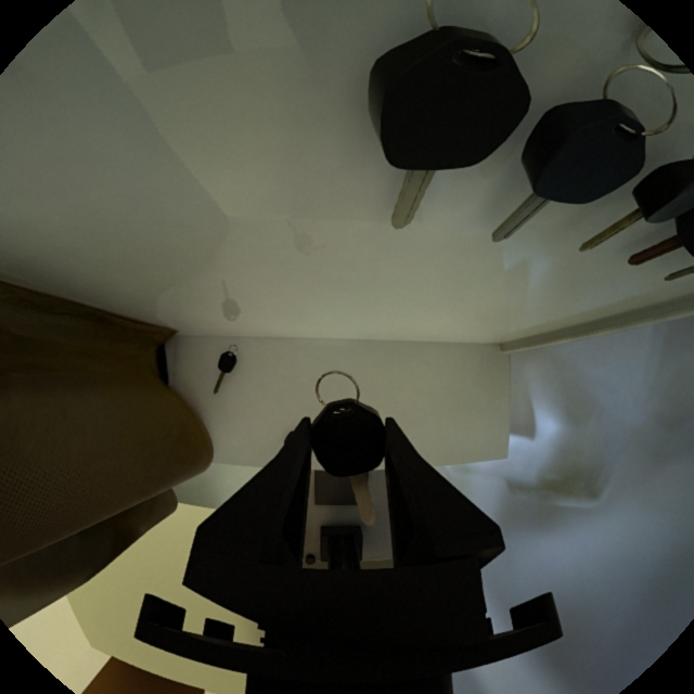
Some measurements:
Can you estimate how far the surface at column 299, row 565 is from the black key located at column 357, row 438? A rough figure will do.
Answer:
6 cm
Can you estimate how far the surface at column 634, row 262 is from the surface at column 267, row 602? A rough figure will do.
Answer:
21 cm
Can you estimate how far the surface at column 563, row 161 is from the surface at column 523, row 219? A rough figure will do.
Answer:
4 cm
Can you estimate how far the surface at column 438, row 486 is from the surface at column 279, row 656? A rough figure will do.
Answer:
6 cm
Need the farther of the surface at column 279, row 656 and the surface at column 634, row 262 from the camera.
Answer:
The surface at column 634, row 262
